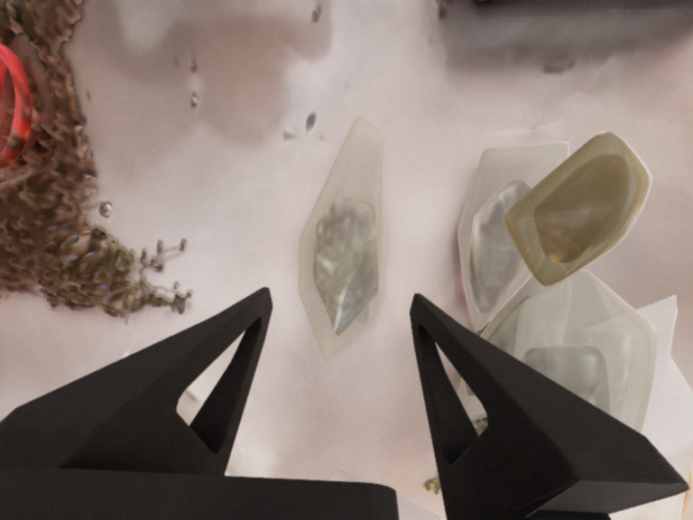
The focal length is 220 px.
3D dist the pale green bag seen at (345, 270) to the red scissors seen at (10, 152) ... 0.256m
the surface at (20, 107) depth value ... 0.156m
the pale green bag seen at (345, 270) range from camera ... 0.147m
